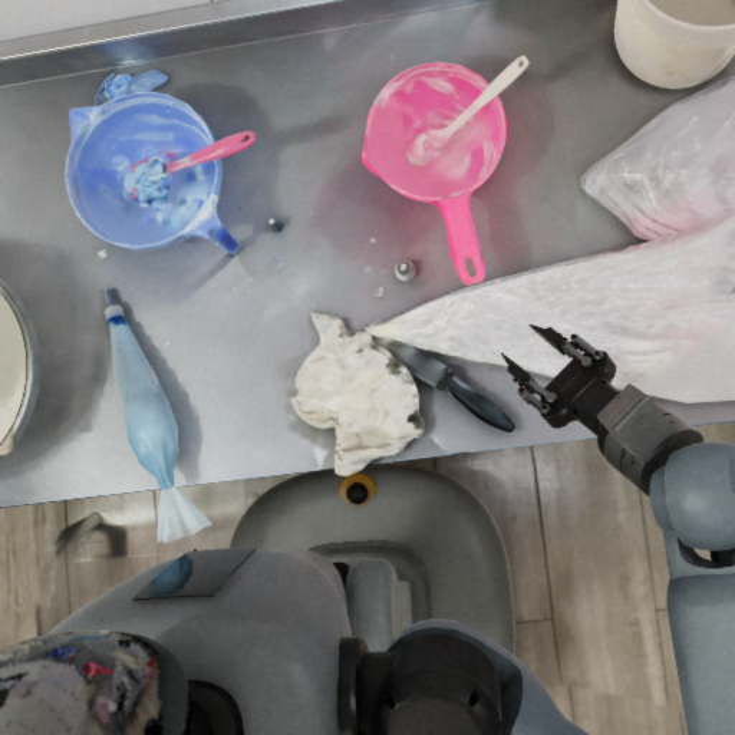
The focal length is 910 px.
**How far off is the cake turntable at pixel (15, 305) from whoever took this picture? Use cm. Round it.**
Roughly 110 centimetres.

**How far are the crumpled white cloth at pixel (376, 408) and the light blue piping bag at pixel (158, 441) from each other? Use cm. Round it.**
Roughly 27 centimetres.

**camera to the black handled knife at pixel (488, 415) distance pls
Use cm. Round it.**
Roughly 111 centimetres.

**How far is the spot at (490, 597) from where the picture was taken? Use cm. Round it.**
Roughly 168 centimetres.

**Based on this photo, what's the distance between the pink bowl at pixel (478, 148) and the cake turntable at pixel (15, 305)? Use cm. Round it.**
Roughly 61 centimetres.

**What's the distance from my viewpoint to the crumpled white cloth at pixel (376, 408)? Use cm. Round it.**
Roughly 112 centimetres.

